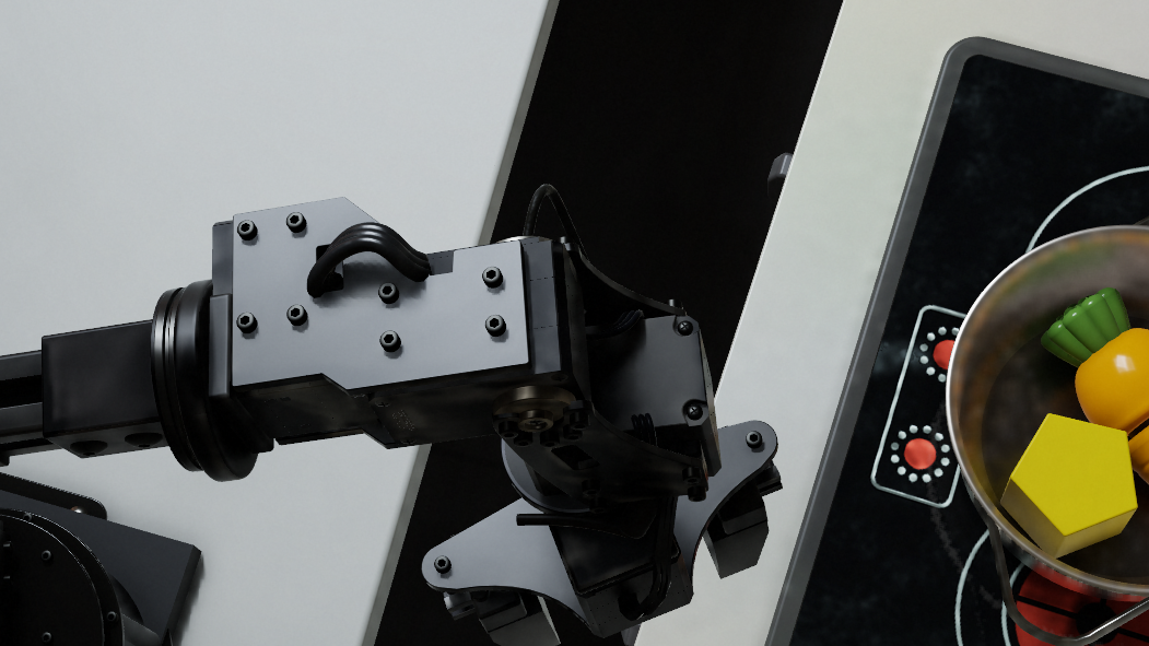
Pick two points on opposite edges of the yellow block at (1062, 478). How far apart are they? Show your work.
Real size ≈ 4.0 cm
Opposite edges: (1023, 455), (1130, 519)
Size in the image = sqrt((1130 - 1023)^2 + (519 - 455)^2) = 125 px
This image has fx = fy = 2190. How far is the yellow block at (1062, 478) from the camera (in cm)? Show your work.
Depth = focal length * real size / size in the image = 2190 * 4.0 / 125 = 70.1 cm
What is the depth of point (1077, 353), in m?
0.731
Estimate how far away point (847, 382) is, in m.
0.768
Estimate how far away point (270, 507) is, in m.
0.902
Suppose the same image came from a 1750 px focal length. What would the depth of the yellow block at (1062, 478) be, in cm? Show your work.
Depth = focal length * real size / size in the image = 1750 * 4.0 / 125 = 56.0 cm
